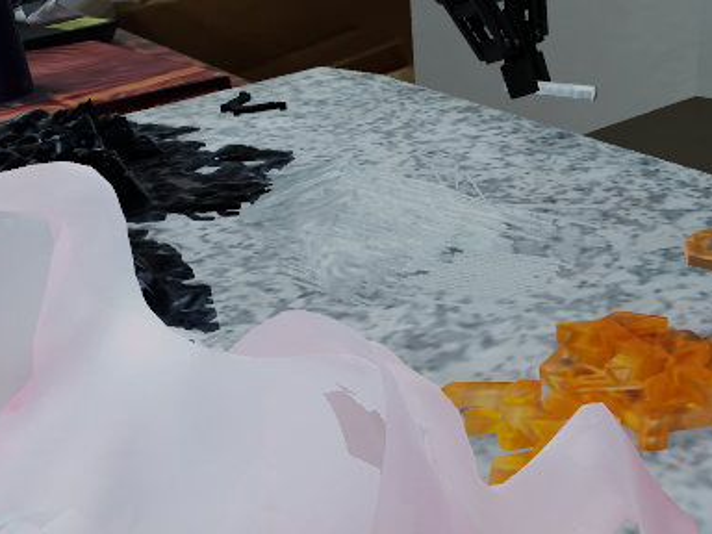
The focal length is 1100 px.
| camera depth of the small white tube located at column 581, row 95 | 58.0 centimeters |
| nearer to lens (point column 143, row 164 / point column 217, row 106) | point column 143, row 164 |
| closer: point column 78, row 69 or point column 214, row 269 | point column 214, row 269 |
